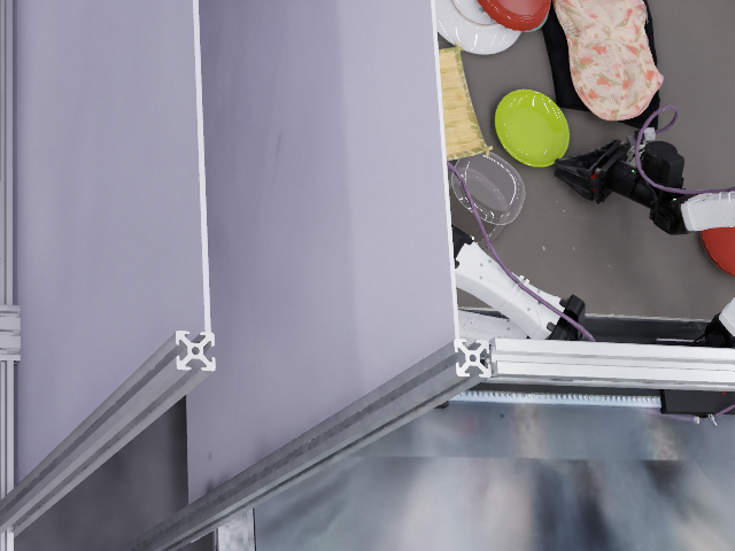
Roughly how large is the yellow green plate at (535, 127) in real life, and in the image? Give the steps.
Actual span ~ 15.2 cm
Edges: (502, 98), (561, 157)
Apparent span = sqrt((561 - 502)**2 + (157 - 98)**2) = 83 px
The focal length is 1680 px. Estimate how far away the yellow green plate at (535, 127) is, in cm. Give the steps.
Distance = focal length * actual span / apparent span = 1680 * 15.2 / 83 = 307.7 cm
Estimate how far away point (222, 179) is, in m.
2.672
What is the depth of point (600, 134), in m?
3.148
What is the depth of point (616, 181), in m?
3.013
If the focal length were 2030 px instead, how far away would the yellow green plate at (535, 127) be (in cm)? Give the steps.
Distance = focal length * actual span / apparent span = 2030 * 15.2 / 83 = 371.8 cm
